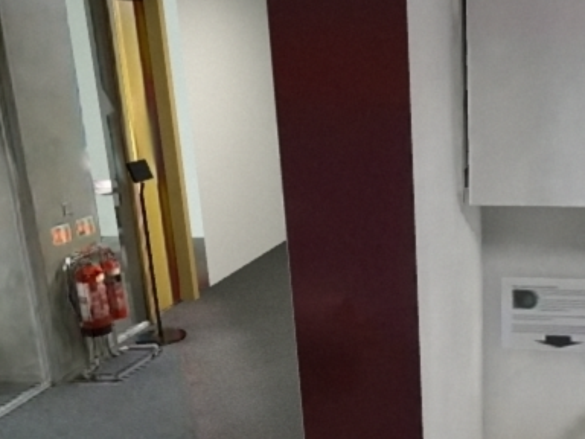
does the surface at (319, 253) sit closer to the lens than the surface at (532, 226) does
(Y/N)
Y
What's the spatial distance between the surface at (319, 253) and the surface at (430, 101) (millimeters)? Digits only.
231
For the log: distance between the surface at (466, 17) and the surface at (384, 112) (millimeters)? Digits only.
318
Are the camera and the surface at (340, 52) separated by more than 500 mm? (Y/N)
Y
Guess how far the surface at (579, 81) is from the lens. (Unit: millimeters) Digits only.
977
